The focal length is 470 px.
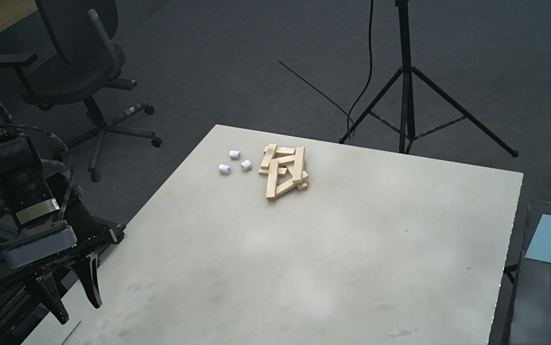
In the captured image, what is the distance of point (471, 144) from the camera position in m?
2.022

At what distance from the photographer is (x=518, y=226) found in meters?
1.668

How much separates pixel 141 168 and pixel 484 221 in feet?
6.185

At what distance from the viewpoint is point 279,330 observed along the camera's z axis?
0.733 metres

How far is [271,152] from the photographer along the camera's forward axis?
3.386ft

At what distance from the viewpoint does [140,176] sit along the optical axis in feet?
7.651

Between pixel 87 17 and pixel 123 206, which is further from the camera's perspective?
pixel 123 206

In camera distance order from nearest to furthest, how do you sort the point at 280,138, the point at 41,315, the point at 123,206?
1. the point at 280,138
2. the point at 41,315
3. the point at 123,206

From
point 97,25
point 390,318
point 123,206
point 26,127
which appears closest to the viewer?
point 26,127

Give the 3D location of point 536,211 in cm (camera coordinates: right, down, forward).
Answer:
(48.2, 7.3, 87.2)

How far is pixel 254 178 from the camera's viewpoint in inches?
39.80

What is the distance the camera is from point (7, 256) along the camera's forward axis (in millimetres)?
562

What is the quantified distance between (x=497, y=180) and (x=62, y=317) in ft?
2.481

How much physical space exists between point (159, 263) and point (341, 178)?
0.392m

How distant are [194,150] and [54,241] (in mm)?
579

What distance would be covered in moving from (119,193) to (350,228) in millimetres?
1668

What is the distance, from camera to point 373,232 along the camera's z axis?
83.8 cm

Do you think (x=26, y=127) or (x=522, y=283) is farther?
(x=522, y=283)

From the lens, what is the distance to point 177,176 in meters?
1.069

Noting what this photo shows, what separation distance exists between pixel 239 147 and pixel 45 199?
0.524m

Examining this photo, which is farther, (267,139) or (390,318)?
(267,139)

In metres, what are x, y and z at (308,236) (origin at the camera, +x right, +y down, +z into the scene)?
(0.060, 0.117, 0.860)

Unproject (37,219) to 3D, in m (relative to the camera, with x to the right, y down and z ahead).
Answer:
(-0.316, 0.062, 0.626)
